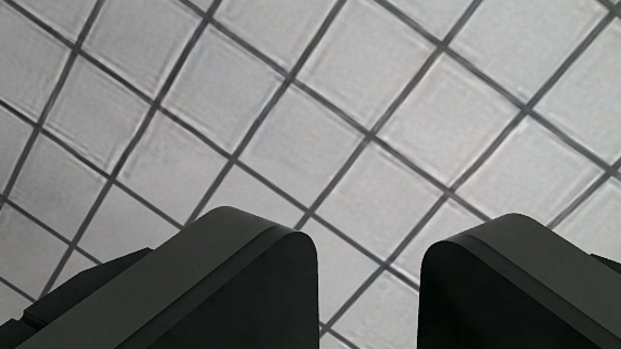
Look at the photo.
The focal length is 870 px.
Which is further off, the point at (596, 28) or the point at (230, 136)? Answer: the point at (230, 136)
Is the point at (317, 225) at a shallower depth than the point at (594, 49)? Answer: no
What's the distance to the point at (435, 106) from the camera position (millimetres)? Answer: 323mm
